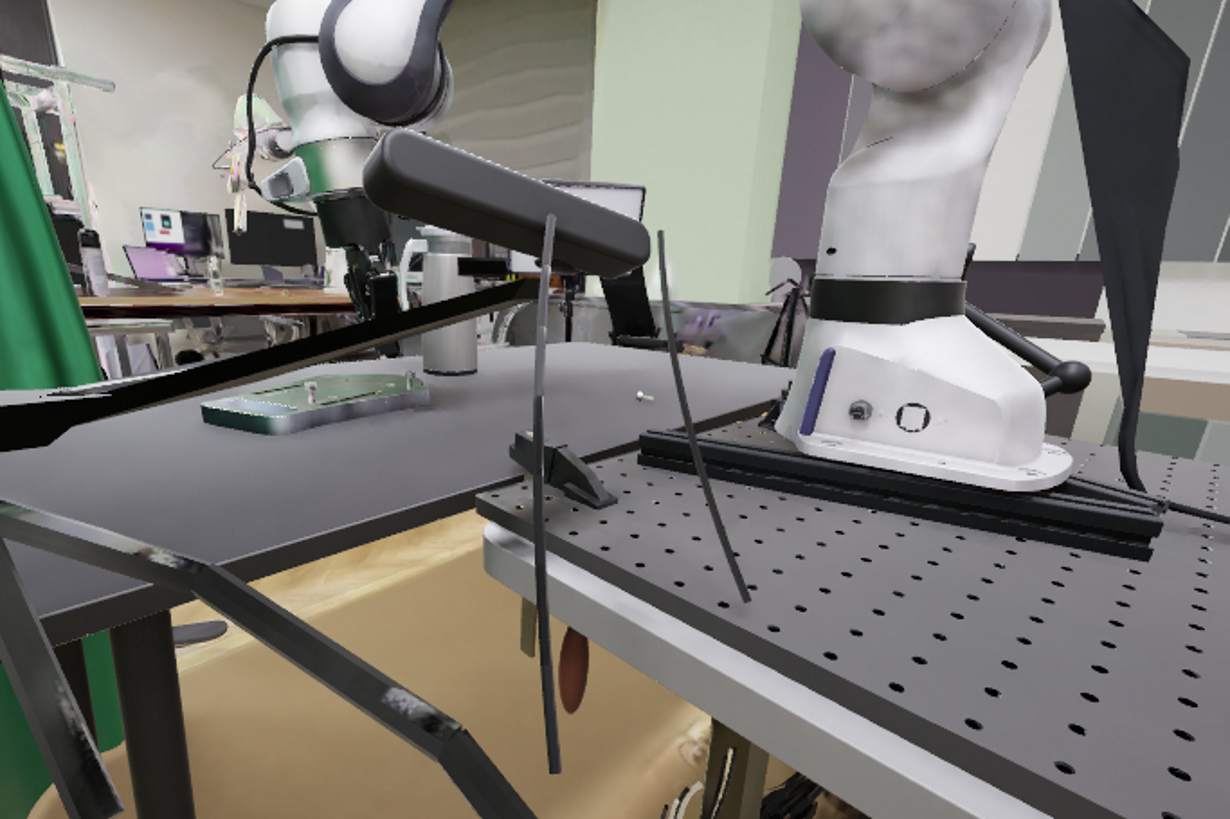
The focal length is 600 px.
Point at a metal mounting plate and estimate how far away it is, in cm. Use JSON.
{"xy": [292, 411], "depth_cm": 64.4}
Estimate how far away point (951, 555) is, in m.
0.399
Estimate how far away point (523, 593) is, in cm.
41.8
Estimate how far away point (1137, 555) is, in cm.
39.8
